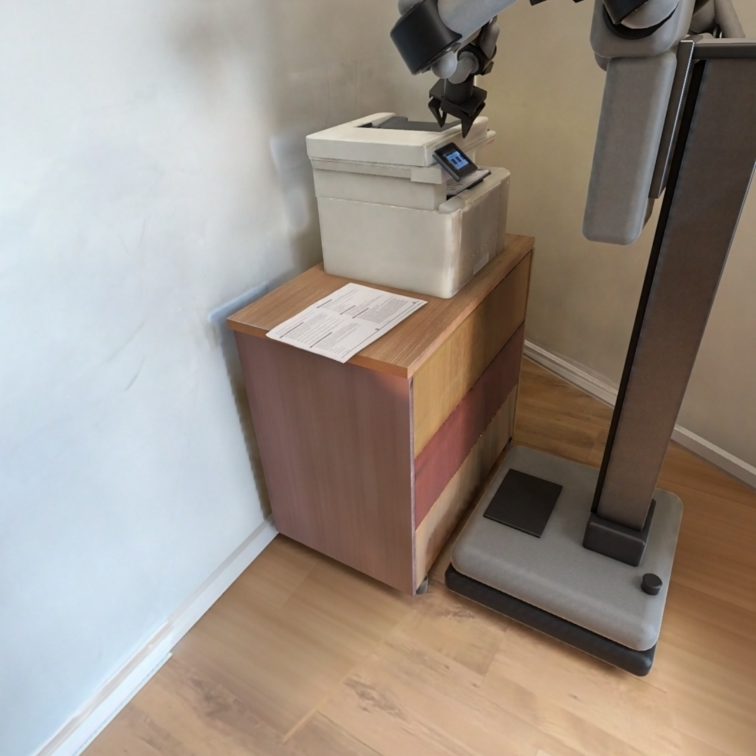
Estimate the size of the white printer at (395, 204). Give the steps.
Real size: about 47.4 cm
Endpoints: (317, 201), (507, 209)
Size in pixels = sqrt((507 - 317)^2 + (209 - 201)^2) = 190 px
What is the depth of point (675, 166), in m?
0.876
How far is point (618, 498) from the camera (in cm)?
123.7
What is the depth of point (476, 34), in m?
0.930
